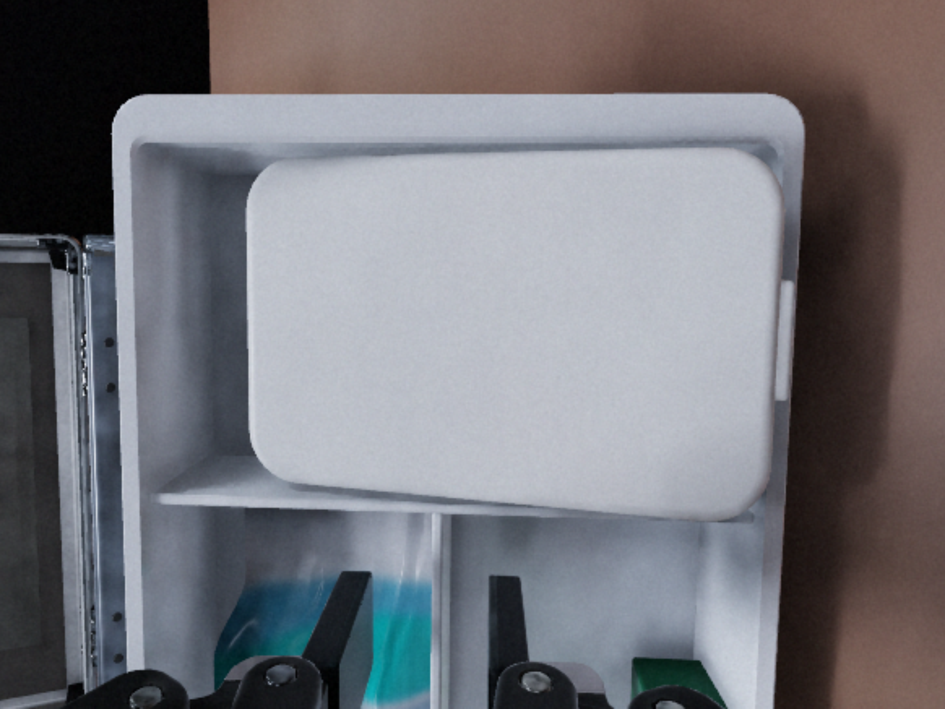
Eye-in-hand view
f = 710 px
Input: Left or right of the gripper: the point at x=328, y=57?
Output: left
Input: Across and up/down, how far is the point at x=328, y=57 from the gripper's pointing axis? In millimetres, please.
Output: left 75 millimetres, up 185 millimetres
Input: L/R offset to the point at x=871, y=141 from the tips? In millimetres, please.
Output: right 91 millimetres
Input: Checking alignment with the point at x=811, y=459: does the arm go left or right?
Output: right
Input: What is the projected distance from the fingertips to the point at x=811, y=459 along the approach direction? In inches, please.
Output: 0.6 inches
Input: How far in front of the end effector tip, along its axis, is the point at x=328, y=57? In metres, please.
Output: 0.245 metres
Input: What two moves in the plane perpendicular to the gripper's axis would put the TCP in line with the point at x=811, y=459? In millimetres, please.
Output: right 85 millimetres, up 31 millimetres
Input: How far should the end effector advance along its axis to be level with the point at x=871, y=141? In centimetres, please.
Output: 0.8 centimetres
